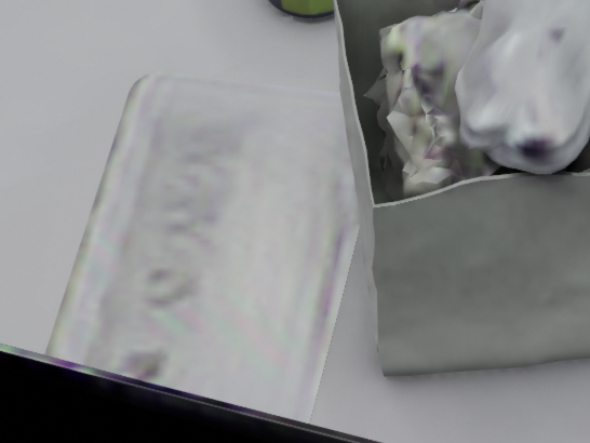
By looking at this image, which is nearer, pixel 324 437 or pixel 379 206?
pixel 324 437

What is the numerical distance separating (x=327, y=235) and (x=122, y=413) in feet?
0.920

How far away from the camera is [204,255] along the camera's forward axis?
0.936 meters

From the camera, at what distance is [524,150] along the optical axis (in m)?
0.772

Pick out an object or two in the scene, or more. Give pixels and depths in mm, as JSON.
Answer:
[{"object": "grey box", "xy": [585, 249], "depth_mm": 829}]

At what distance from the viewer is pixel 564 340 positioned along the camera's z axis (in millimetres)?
877

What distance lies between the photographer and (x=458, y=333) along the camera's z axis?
2.846 ft

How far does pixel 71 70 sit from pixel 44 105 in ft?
0.076

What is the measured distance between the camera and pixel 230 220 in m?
0.945

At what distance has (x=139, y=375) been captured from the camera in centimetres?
90.6

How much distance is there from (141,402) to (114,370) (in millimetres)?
239

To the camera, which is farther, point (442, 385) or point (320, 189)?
point (320, 189)

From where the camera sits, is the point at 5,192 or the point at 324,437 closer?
the point at 324,437

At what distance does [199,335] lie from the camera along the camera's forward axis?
0.914 m

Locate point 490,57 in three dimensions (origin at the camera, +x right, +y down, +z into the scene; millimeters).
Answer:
(73, -61, 779)

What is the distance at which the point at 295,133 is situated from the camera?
3.177 feet

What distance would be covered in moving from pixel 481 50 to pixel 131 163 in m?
0.235

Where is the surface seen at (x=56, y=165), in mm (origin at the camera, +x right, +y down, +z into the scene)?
(-111, -26, 971)
